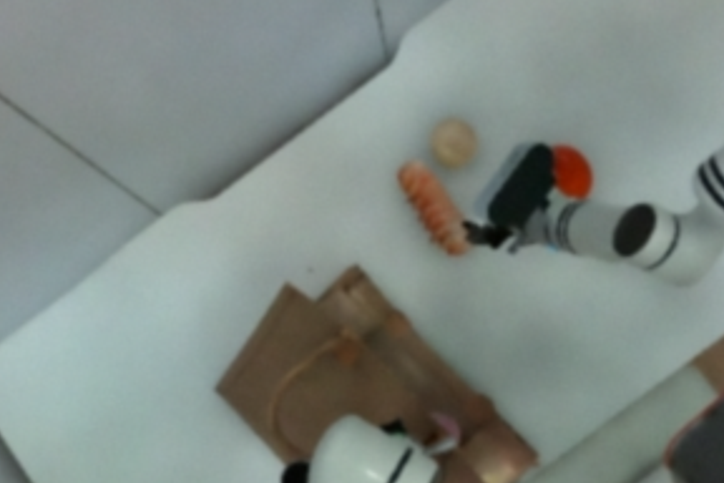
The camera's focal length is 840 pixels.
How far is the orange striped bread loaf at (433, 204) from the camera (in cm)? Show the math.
Actual size ~ 14.6 cm
Edges: (409, 161), (462, 255)
Size in the image = sqrt((462 - 409)**2 + (255 - 161)**2) = 108 px
Distance = focal length * actual size / size in the image = 840 * 14.6 / 108 = 113.6 cm
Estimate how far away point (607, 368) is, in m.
1.131
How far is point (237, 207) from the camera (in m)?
1.194
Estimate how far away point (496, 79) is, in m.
1.174
